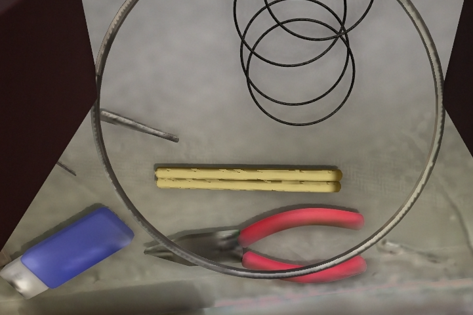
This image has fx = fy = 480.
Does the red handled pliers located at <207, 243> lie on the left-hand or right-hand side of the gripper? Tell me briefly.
left
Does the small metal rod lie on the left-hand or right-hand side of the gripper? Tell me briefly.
left
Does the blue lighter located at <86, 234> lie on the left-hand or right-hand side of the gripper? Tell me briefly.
left
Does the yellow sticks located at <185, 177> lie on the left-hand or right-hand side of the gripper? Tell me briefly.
left
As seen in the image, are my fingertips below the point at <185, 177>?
no
